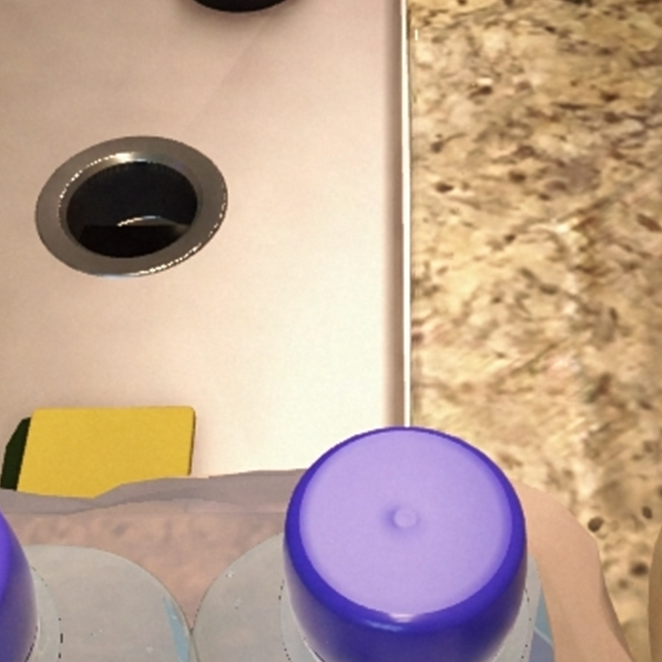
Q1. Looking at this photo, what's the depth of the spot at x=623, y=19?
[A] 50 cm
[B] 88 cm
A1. [A] 50 cm

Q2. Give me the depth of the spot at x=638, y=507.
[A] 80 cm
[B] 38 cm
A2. [B] 38 cm

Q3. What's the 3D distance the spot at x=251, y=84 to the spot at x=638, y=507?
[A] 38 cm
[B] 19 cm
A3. [A] 38 cm

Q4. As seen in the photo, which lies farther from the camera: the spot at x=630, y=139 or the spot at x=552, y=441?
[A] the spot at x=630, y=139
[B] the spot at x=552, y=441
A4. [A] the spot at x=630, y=139

